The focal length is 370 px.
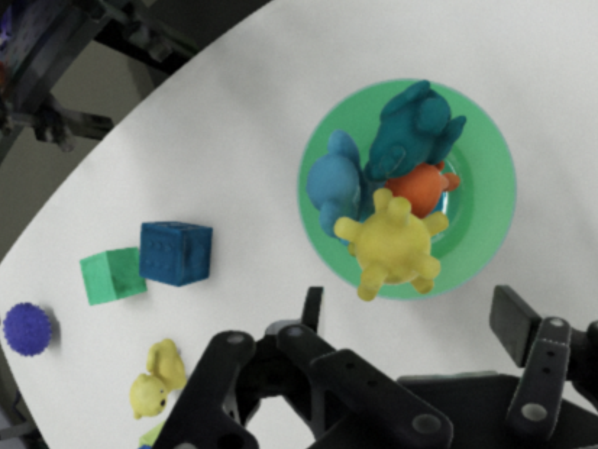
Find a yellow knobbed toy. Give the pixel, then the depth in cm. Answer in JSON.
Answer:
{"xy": [384, 254], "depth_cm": 20.8}

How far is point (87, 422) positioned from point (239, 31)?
0.612 meters

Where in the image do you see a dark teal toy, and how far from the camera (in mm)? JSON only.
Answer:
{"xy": [419, 119], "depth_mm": 215}

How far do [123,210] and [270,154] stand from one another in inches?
8.12

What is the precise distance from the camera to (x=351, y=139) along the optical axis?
254 millimetres

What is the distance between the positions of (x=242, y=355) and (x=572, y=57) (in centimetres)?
36.6

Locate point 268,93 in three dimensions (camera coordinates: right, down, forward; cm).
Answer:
(-3.2, -13.1, 35.7)

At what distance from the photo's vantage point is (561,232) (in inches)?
10.59

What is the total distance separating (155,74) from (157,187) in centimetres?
85.2

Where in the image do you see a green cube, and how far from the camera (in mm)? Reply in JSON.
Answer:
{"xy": [106, 281], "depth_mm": 370}

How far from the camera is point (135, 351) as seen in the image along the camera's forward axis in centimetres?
42.9

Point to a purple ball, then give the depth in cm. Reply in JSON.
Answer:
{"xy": [32, 335], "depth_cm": 43.4}

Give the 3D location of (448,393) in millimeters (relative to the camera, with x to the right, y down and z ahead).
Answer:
(37, 43, 83)

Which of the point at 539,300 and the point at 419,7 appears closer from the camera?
the point at 539,300

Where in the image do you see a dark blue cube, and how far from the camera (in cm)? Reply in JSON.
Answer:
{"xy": [178, 257], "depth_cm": 33.2}

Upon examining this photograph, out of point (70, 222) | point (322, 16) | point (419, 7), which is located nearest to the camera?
point (419, 7)

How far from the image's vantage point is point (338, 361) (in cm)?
9.1

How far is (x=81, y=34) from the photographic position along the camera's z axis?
324 millimetres

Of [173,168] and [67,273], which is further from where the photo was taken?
[67,273]

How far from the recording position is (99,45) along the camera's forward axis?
4.744 feet

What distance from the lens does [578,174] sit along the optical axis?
261 millimetres

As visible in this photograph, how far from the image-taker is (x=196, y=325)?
39.4cm
